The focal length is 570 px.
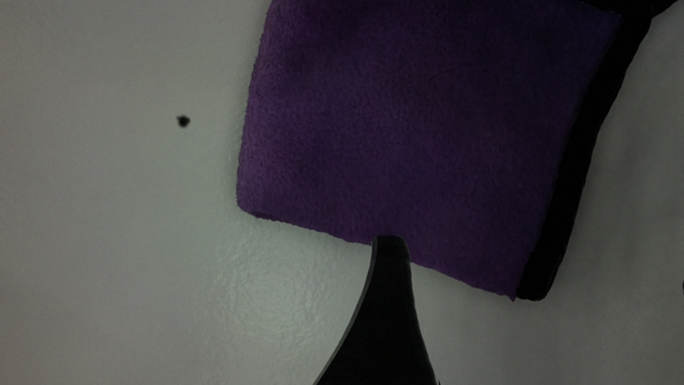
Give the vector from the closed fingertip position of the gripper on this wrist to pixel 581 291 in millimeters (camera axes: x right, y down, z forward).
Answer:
(44, 22, 89)

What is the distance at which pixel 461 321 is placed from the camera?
0.211 m

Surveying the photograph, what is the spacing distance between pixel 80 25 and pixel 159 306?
9.9cm

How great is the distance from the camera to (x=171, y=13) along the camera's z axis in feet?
0.590

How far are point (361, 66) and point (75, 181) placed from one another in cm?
10.4

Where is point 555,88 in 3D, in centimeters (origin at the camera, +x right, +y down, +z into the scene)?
(6.5, -3.2, 17.5)

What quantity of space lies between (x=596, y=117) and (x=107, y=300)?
0.176 m

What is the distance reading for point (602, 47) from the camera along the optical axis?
17.0 centimetres

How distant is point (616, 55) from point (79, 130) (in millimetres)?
171

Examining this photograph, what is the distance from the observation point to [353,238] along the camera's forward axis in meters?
0.183

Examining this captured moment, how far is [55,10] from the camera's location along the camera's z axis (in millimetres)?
179

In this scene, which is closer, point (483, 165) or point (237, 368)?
point (483, 165)

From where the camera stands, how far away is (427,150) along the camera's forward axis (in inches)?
7.01

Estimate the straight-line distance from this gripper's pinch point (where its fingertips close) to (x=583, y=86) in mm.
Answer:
78

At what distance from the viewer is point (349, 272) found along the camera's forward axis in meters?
0.204

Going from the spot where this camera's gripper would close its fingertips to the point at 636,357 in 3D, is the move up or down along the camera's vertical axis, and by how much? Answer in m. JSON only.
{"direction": "down", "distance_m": 0.048}

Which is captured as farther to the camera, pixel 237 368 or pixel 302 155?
pixel 237 368

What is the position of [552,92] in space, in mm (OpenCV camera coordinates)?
(64, -31, 175)

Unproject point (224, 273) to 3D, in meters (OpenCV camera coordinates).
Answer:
(-0.042, 0.029, 0.203)

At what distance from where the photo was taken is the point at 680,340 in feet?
0.705

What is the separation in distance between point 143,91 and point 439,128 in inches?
3.79

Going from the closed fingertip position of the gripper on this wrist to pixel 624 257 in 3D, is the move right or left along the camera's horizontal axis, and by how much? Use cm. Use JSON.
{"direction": "right", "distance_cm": 5.8}

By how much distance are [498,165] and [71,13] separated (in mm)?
142

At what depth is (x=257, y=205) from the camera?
179mm

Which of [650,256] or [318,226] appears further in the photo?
[650,256]
